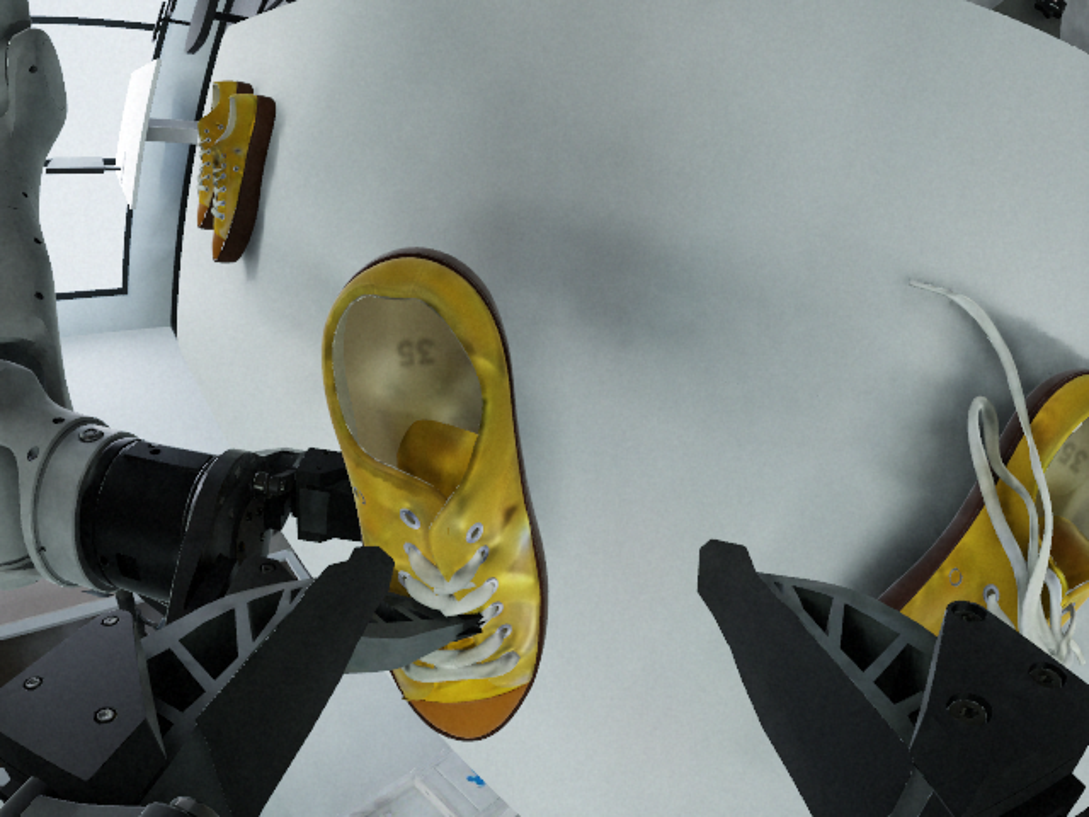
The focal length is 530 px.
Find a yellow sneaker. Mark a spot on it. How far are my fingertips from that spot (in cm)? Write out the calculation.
Where the fingertips would meet: pixel (532, 563), depth ≈ 12.4 cm
Yellow sneaker: pixel (443, 448), depth ≈ 16.1 cm
Forward = object depth - fingertip depth = 16.1 - 12.4 = 3.7 cm
Right of the fingertips ≈ -2.8 cm
Down from the fingertips ≈ -2.5 cm
Distance = √(forward² + right² + down²) = √(3.7² + (-2.8)² + (-2.5)²) = 5.3 cm
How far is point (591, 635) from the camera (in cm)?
33.0
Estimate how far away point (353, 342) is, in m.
0.18
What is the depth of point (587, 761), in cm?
35.0
